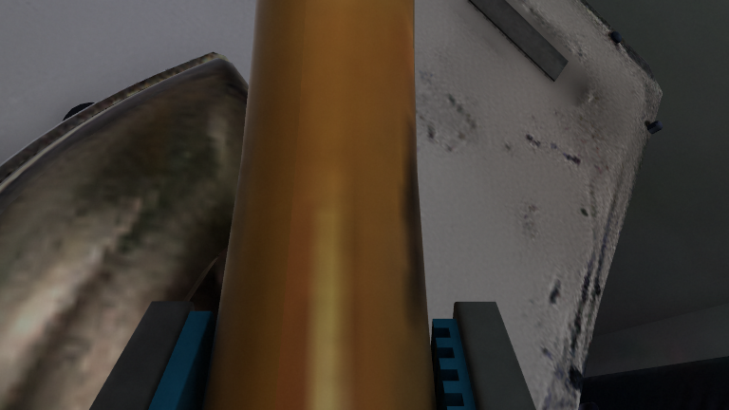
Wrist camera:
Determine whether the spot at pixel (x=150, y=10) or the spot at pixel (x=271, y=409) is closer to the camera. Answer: the spot at pixel (x=271, y=409)
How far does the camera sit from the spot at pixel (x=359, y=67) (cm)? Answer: 8.8 centimeters
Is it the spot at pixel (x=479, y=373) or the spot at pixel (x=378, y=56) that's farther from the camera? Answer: the spot at pixel (x=378, y=56)
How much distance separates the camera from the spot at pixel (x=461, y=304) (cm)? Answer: 8.3 centimeters
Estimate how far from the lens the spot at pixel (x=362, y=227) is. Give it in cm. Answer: 7.4 centimeters
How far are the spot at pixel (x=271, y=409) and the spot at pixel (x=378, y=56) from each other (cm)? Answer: 5.4 centimeters
